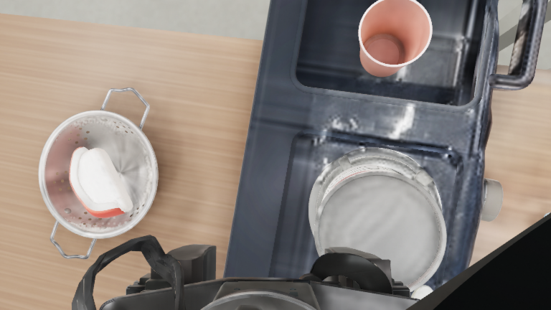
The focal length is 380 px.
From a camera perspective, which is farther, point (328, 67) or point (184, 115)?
point (184, 115)

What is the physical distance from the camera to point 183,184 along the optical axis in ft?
1.042

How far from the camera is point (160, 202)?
0.321 m

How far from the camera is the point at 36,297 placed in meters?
0.337

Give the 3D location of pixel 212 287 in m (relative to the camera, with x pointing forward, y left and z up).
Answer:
(0.116, 0.019, -0.041)

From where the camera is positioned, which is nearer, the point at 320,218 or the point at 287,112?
the point at 320,218

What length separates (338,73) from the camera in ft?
0.924

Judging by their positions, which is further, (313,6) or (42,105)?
(42,105)

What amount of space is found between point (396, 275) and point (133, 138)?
22.3 cm

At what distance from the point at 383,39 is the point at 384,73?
34 millimetres

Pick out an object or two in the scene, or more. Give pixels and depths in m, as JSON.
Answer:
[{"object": "pink plastic cup", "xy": [403, 44], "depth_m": 0.271}, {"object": "silver colander", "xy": [135, 168], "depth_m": 0.315}]

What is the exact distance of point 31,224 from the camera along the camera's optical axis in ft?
1.108

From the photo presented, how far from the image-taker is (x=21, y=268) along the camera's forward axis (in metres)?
0.339

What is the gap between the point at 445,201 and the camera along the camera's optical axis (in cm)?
24.7

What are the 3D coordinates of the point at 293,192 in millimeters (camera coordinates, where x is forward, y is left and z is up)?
(262, -12, -26)

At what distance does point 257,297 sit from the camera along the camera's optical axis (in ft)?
0.238

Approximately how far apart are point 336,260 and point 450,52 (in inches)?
8.28

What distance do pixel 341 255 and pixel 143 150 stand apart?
8.89 inches
